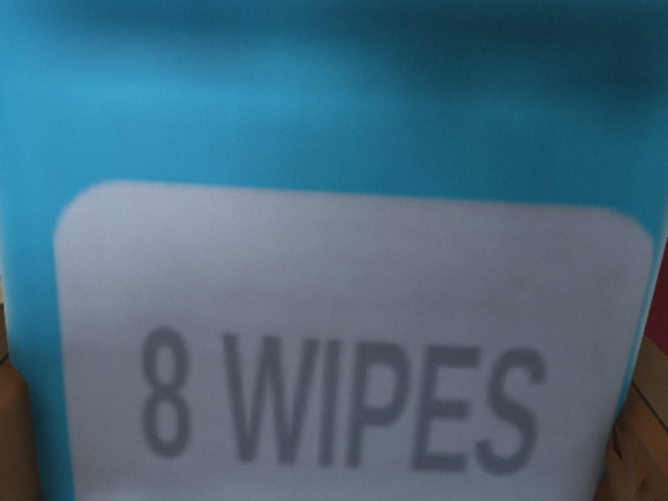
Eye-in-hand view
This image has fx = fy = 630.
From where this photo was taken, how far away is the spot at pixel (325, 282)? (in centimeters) 4.6 centimeters
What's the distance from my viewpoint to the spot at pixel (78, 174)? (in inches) 1.7 inches
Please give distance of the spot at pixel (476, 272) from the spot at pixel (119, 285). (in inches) 1.0 inches
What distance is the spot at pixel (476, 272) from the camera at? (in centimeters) 4.5 centimeters
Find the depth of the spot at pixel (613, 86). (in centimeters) 4.1 centimeters
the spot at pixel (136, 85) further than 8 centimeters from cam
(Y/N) N
